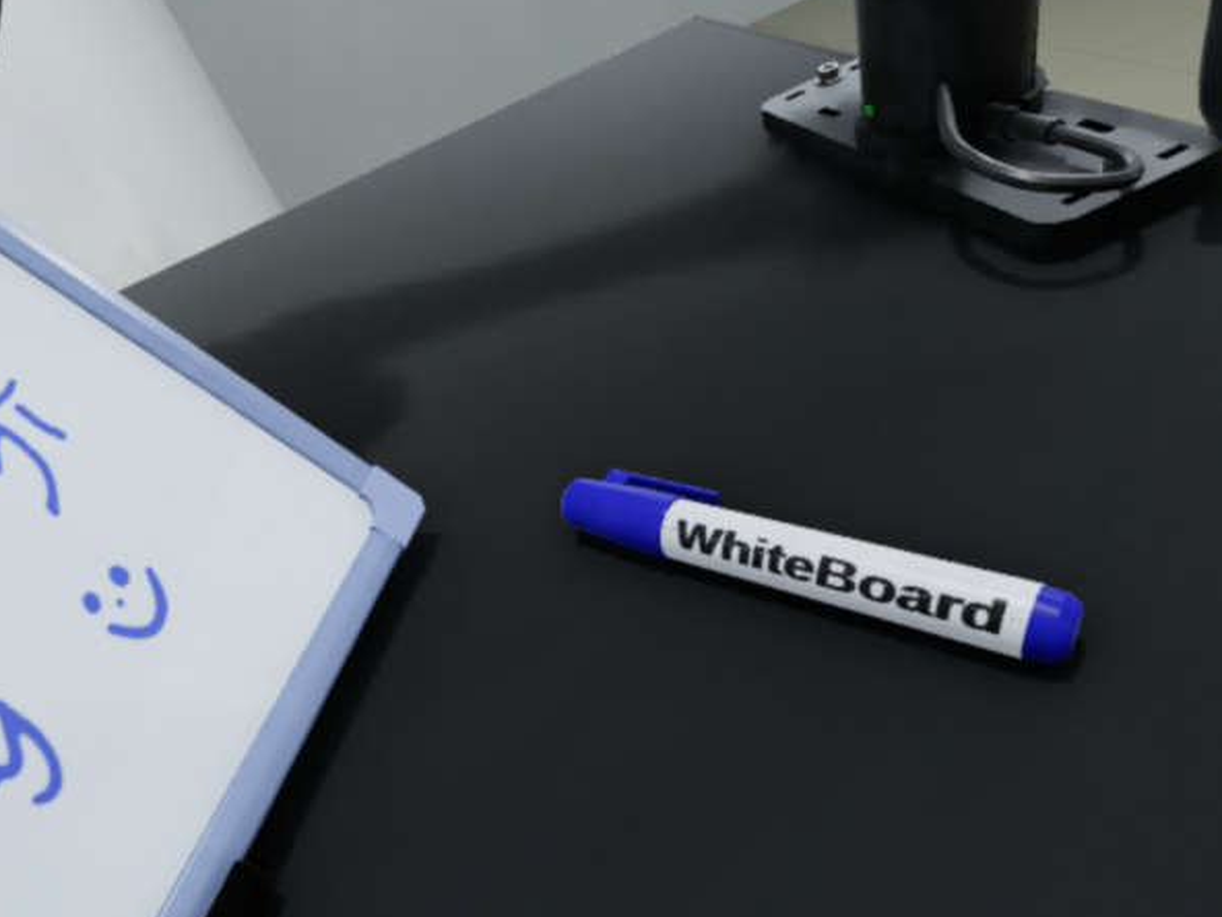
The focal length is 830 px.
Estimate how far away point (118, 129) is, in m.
1.35
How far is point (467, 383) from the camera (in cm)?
34.5
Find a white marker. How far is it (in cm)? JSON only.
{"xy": [942, 595], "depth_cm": 18.1}
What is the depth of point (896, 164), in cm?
32.4
